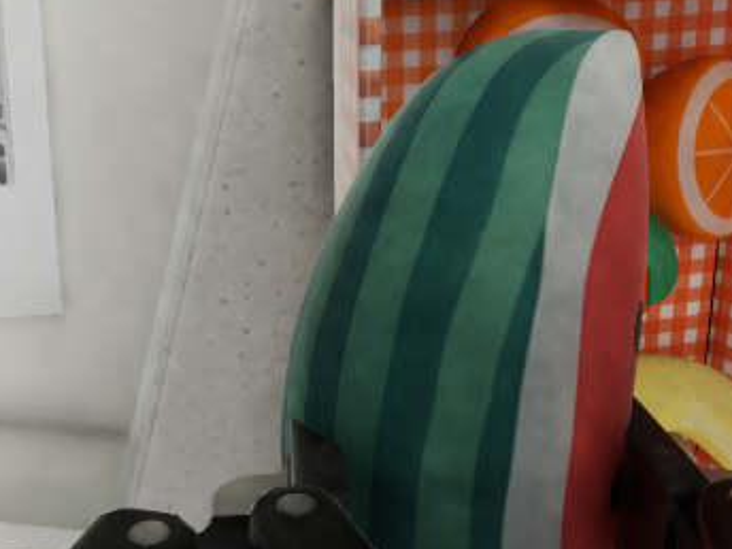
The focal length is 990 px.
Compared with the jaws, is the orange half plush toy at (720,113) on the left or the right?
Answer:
Confirmed: right.
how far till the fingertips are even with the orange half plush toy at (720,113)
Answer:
13.0 centimetres ahead.
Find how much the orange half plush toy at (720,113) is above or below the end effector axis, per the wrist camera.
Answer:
Roughly 3.9 centimetres up.
